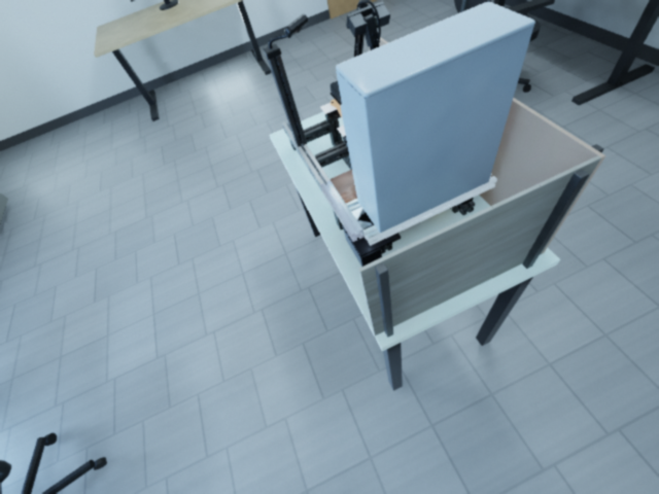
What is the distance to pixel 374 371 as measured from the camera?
63.39 inches

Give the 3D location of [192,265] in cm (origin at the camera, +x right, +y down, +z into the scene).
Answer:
(-94.3, 12.4, 222.2)

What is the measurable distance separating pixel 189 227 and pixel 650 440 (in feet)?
8.965

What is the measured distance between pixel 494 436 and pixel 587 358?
0.563 m

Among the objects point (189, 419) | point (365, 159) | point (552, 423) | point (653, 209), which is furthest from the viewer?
point (653, 209)

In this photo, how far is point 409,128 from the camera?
27.79 inches

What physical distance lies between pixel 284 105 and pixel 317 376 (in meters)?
1.267

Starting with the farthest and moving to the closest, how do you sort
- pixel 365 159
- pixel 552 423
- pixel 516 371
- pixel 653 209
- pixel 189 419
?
pixel 653 209
pixel 189 419
pixel 516 371
pixel 552 423
pixel 365 159

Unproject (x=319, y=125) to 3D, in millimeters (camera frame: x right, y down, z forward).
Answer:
(-40, -498, 1322)

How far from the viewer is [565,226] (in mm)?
1849

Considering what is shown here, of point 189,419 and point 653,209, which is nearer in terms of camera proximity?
point 189,419

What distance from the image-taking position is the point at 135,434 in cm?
165.8

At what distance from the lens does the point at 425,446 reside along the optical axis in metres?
1.398

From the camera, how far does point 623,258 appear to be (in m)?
1.685

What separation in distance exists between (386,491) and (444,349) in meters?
0.659

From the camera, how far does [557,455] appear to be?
1.298 meters

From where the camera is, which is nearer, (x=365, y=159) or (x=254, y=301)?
(x=365, y=159)

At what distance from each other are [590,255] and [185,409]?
89.85 inches

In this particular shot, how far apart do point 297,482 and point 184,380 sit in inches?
31.44

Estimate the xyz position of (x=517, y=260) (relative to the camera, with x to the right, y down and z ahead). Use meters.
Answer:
(0.533, 0.039, 0.919)

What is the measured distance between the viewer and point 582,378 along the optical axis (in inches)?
56.20

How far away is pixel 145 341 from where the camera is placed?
195.5 centimetres
